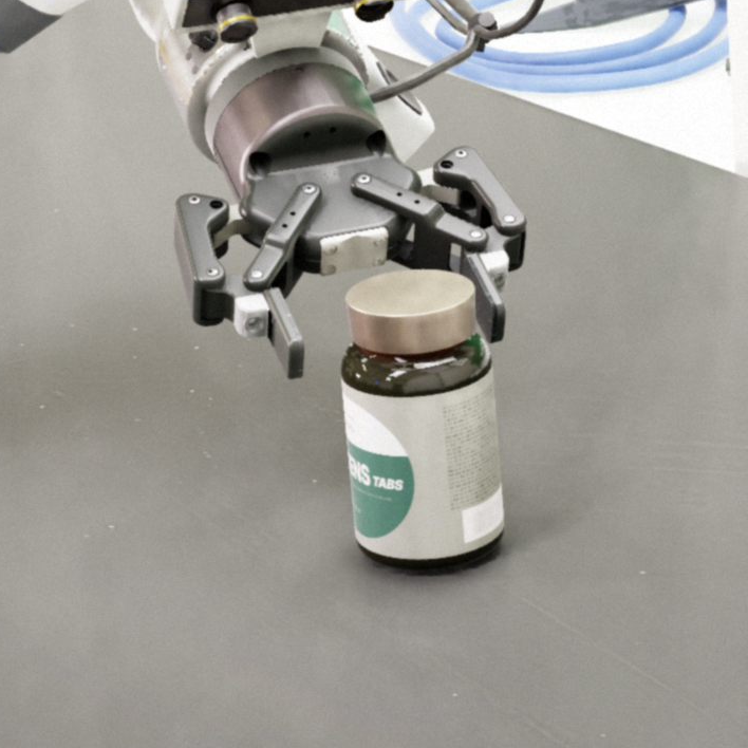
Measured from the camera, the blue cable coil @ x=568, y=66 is 2.32 meters away.
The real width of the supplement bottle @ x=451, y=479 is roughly 0.06 meters.
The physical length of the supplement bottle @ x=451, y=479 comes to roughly 0.09 meters.
